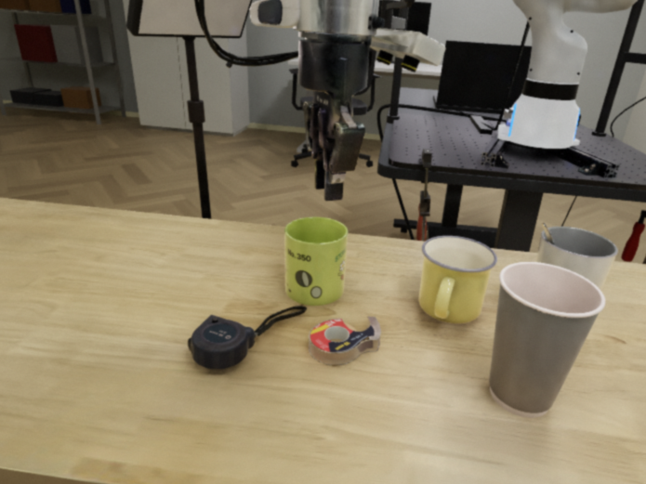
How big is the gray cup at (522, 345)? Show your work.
True size ≈ 15.1 cm
Edges: (494, 399), (563, 268)
Apparent size = √((563 - 494)² + (399 - 268)²) = 148 px
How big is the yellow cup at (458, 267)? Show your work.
True size ≈ 12.1 cm
Edges: (455, 323), (460, 236)
Apparent size = √((460 - 455)² + (323 - 236)²) = 87 px
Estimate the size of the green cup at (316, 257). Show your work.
True size ≈ 12.5 cm
Edges: (316, 217), (316, 305)
Apparent size = 305 - 217 = 88 px
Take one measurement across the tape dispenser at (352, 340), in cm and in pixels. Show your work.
True size ≈ 8.3 cm
Edges: (308, 344), (380, 338)
Apparent size = √((380 - 308)² + (344 - 338)²) = 72 px
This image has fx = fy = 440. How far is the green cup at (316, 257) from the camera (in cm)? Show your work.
Distance from the camera = focal length × true size / apparent size = 440 × 12.5 / 88 = 62.5 cm
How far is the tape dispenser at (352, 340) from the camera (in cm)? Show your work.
Distance from the camera = focal length × true size / apparent size = 440 × 8.3 / 72 = 50.7 cm
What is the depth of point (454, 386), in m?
0.475
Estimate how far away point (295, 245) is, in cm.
56.4
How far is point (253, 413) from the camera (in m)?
0.428
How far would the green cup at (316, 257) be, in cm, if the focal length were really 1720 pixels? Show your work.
Distance from the camera = focal length × true size / apparent size = 1720 × 12.5 / 88 = 244.3 cm
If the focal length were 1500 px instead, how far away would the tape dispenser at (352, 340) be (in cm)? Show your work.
Distance from the camera = focal length × true size / apparent size = 1500 × 8.3 / 72 = 172.9 cm
